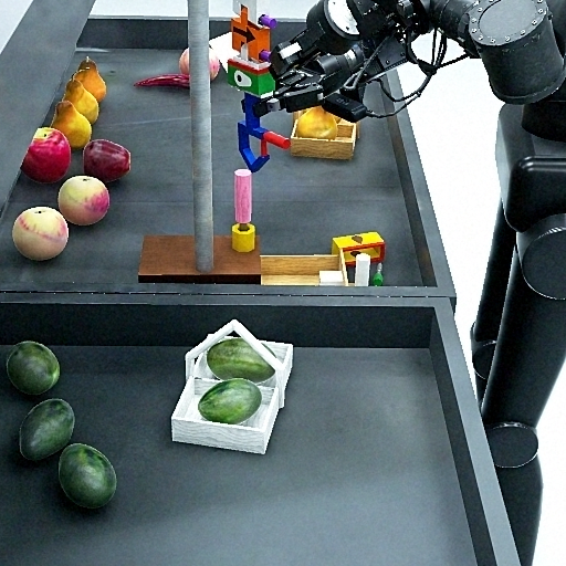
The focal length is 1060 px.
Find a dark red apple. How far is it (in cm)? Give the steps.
Position in the image: (102, 167)
Edge pixels: (83, 161), (130, 161)
Apparent size = 130 - 83 = 47 px
True size ~ 8.1 cm
Depth = focal length * true size / apparent size = 1060 * 8.1 / 47 = 182.7 cm
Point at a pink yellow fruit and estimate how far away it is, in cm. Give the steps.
Position in the image: (33, 236)
Edge pixels: (13, 240), (67, 226)
Apparent size = sqrt((67 - 13)**2 + (240 - 226)**2) = 56 px
True size ~ 8.4 cm
Depth = focal length * true size / apparent size = 1060 * 8.4 / 56 = 159.0 cm
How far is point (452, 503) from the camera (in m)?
1.232
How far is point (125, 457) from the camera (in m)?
1.288
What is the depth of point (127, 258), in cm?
167.7
